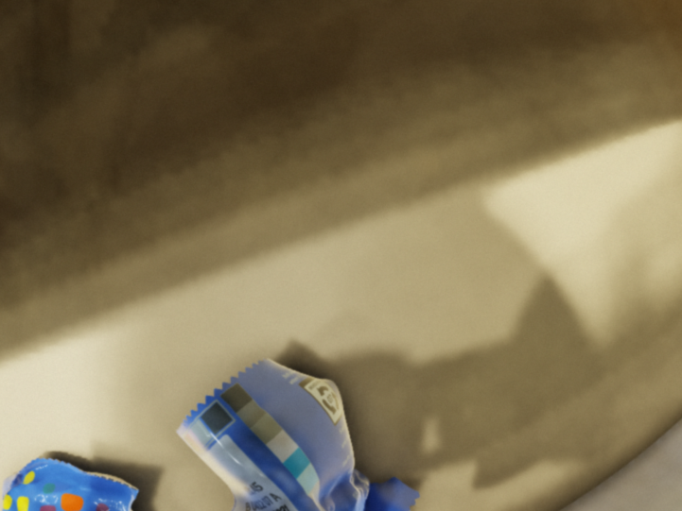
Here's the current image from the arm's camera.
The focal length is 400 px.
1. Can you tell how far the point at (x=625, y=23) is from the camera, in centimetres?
The depth is 12.9 cm.
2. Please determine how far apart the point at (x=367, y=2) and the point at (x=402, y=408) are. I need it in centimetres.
Straight line: 13.0 cm.
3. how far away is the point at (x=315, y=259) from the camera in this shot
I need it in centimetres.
Approximately 11.2 cm.
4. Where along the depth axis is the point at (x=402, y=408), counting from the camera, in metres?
Depth: 0.113 m.
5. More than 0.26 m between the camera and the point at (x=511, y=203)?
Nope.
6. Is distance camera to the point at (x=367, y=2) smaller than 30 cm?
Yep.
